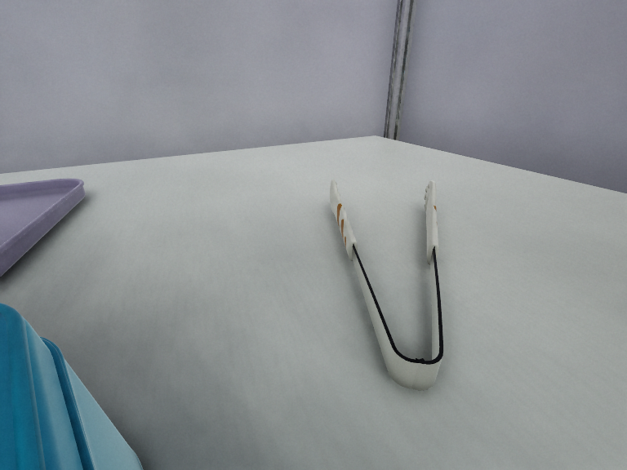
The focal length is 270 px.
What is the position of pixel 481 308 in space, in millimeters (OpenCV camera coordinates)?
(80, 35, 127)

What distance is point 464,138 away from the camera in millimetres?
470

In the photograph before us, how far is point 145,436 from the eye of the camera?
84 mm

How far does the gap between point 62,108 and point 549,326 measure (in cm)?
60.2

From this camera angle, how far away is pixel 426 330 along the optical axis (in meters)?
0.117

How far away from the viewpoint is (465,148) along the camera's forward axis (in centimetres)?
47.1

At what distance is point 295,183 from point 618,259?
260 mm

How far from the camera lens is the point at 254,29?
44.6cm

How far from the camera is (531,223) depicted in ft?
0.663

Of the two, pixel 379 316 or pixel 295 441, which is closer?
pixel 295 441

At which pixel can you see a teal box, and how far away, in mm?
(24, 383), 37 mm

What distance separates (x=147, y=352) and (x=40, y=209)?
0.240 meters

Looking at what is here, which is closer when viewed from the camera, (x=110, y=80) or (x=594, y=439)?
(x=594, y=439)

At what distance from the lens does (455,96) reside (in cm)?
47.0

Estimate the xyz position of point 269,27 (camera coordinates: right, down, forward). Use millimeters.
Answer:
(-76, -354, 452)

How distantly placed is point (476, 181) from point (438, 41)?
0.348 metres

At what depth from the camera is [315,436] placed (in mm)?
82

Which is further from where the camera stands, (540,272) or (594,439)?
(540,272)
